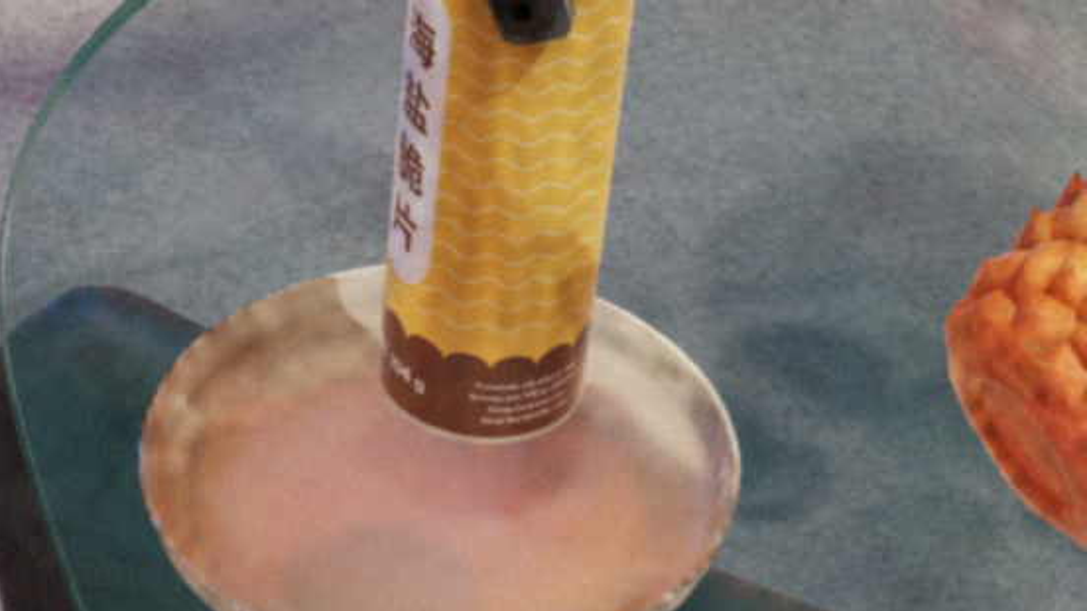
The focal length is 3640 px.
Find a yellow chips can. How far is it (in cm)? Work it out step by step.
Location: (461, 223)
Edges: (392, 207), (604, 226)
Span in the image = √((604 - 392)² + (226 - 207)²) = 213 px
Real span ≈ 6.6 cm
Distance from the camera = focal length × real span / span in the image = 3640 × 6.6 / 213 = 112.8 cm
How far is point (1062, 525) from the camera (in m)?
0.950
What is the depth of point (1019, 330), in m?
0.914
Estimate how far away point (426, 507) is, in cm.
119.7
